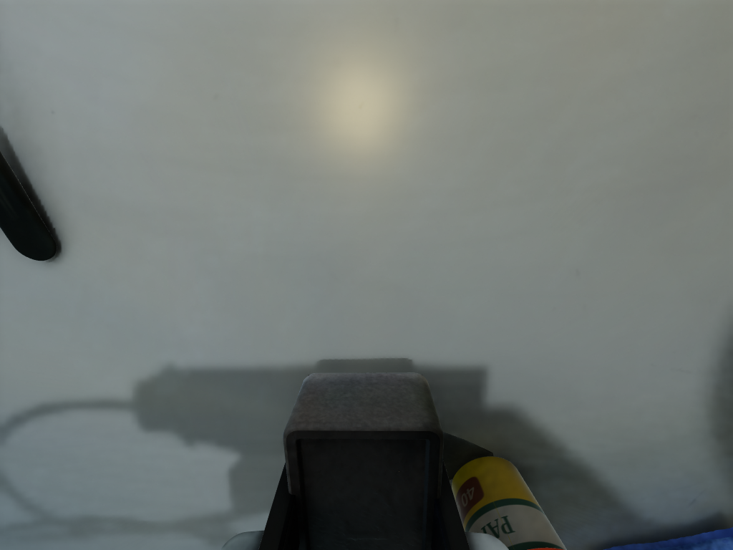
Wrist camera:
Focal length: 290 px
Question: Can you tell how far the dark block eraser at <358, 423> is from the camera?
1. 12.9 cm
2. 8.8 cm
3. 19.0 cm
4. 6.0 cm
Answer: 2

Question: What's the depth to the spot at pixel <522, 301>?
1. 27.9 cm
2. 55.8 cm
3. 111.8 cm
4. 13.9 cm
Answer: 4

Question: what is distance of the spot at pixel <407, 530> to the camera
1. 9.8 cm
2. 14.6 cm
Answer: 1

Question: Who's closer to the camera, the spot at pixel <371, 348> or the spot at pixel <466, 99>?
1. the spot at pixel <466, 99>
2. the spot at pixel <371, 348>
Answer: 1

